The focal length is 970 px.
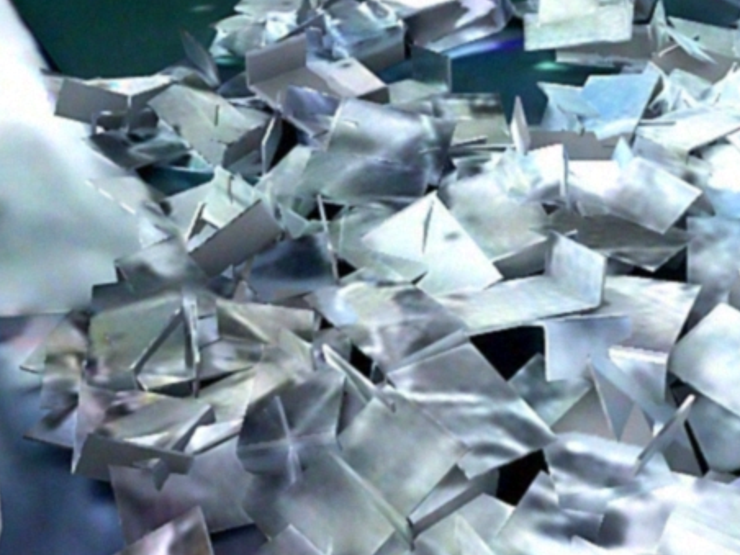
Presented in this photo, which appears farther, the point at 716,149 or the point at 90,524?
the point at 716,149

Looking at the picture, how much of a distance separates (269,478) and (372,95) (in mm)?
139

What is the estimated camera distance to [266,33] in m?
0.293

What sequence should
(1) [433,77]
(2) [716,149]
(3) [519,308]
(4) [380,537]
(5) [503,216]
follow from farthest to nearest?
(1) [433,77]
(2) [716,149]
(5) [503,216]
(3) [519,308]
(4) [380,537]

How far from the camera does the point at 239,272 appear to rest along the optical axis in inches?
8.38

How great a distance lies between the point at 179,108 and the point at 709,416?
0.158 metres

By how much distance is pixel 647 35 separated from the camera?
31.4 centimetres

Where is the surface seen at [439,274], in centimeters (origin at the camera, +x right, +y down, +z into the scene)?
(1.5, -0.1, 21.1)

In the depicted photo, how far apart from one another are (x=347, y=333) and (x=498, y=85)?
134 millimetres

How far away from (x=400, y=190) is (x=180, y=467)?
0.095m

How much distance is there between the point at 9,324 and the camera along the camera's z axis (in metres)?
0.212

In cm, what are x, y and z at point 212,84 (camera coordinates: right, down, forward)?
(-4.5, -5.5, 27.7)

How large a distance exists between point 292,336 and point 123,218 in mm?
74

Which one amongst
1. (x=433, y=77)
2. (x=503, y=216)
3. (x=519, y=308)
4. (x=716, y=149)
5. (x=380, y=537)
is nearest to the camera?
(x=380, y=537)

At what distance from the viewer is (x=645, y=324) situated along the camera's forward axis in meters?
0.195

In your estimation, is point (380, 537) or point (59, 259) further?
point (59, 259)

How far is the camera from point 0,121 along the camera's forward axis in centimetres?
27.0

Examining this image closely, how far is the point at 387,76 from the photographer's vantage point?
30.0 centimetres

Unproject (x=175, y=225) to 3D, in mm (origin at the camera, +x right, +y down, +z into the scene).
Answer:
(-45, -12, 226)

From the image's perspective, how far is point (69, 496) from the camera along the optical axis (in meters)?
0.179

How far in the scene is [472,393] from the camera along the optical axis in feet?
0.590

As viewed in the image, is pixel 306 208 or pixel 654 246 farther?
pixel 306 208
